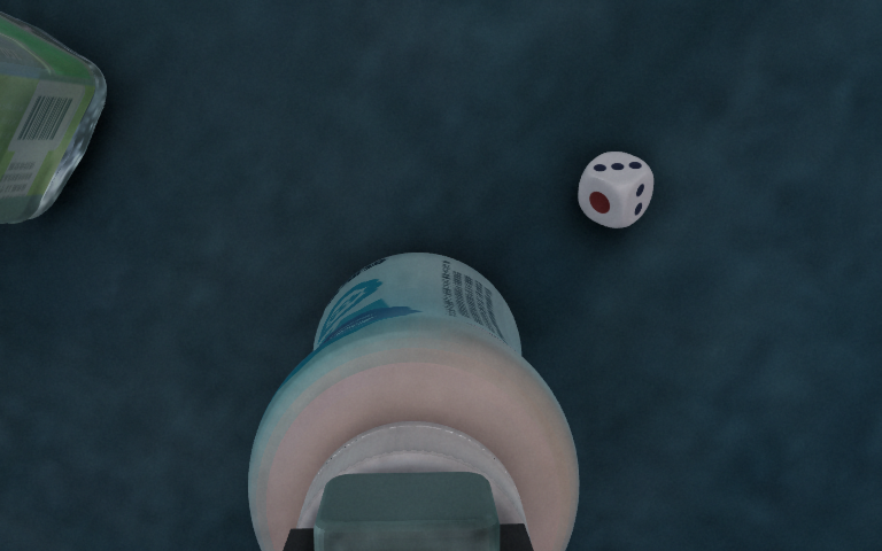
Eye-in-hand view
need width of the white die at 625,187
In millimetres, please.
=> Just about 23 mm.
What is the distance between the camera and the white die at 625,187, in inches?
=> Its depth is about 11.6 in.
